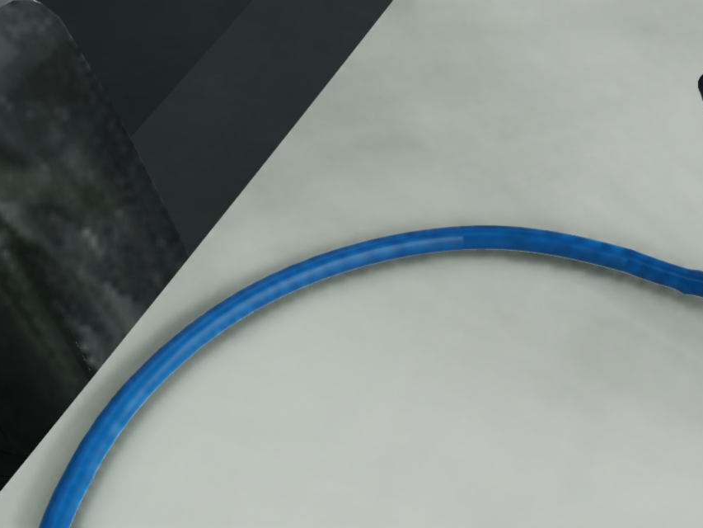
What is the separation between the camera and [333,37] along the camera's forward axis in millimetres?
1664

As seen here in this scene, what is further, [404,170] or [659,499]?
[404,170]

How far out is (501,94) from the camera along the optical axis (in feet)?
1.371

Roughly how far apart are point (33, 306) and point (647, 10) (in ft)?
0.745

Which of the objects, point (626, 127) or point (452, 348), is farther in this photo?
point (626, 127)

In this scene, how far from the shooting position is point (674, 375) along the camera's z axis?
0.361 meters

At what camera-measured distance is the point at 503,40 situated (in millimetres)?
433

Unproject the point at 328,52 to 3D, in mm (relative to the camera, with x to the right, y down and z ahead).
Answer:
(-22, -204, 1647)

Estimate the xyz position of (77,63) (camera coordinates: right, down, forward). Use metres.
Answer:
(-0.092, -0.067, 0.573)

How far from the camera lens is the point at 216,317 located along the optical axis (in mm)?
344

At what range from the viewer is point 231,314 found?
1.135ft

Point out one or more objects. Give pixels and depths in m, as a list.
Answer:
- blue ethernet cable (291, 278): 0.355 m

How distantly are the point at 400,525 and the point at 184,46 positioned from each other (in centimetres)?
133.2

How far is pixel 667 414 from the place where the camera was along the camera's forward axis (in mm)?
353

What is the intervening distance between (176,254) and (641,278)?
0.265 metres

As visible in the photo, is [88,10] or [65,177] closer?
[65,177]

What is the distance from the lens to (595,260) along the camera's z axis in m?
0.374

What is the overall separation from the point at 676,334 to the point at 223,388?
0.330 ft
